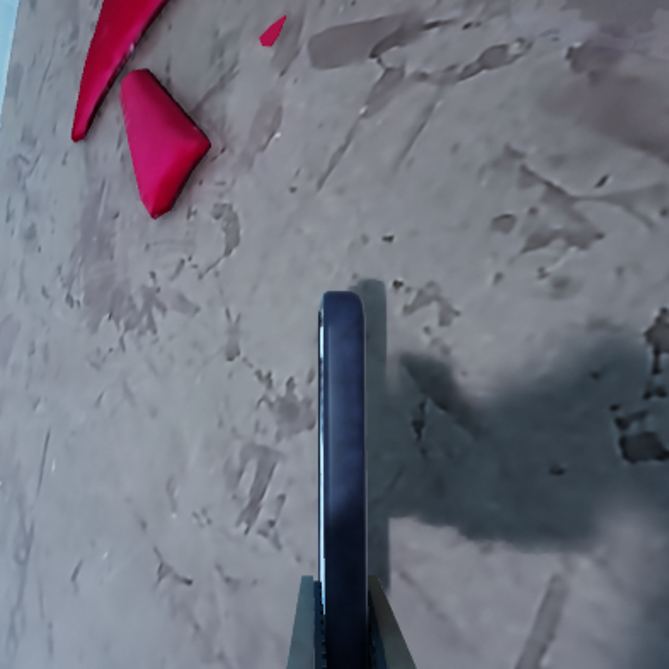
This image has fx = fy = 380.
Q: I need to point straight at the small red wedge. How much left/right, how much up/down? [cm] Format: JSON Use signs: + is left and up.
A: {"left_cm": 13.5, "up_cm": 27.2}
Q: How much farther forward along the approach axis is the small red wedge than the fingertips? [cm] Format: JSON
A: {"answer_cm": 17.5}
